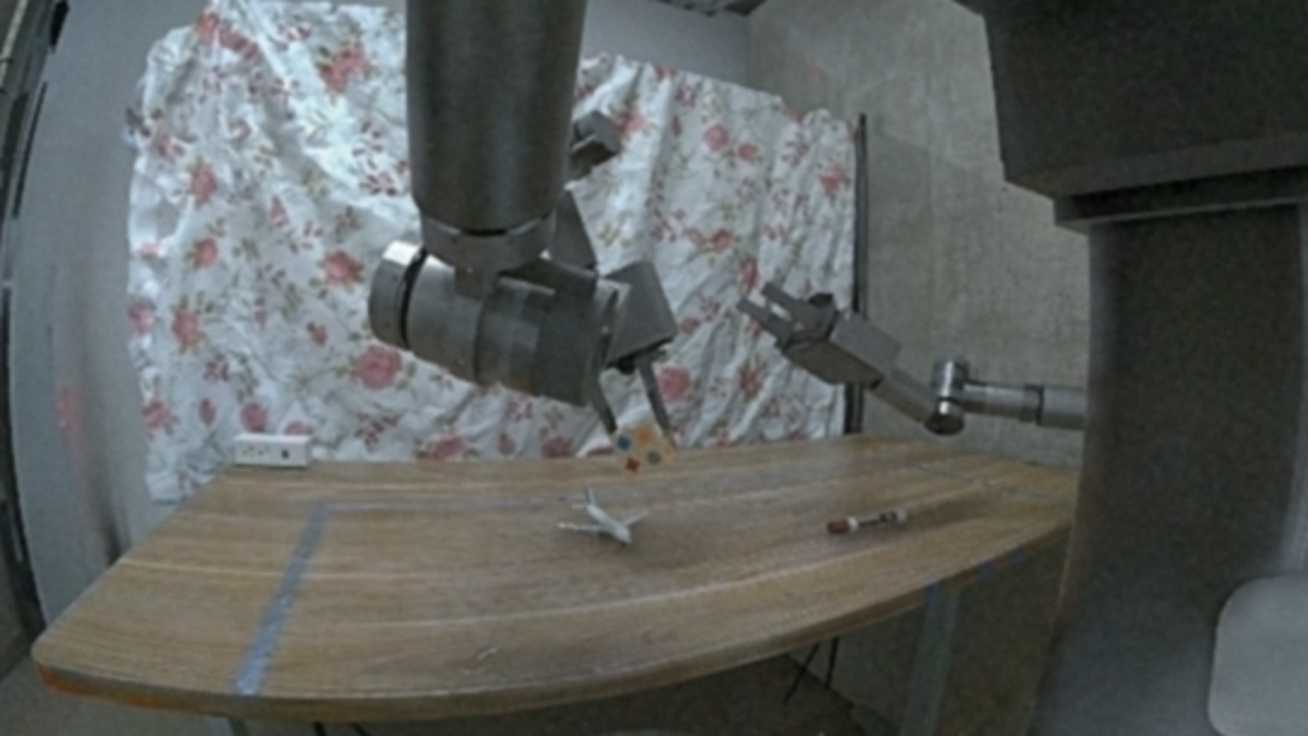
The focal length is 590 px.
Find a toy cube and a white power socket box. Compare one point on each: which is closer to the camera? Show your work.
Toy cube: pixel (640, 438), depth: about 58.3 cm
White power socket box: pixel (277, 450), depth: about 79.6 cm
Compare the depths: 58.3 < 79.6
Closer: toy cube
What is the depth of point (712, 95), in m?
1.28
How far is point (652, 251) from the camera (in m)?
1.21
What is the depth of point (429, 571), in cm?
53.2
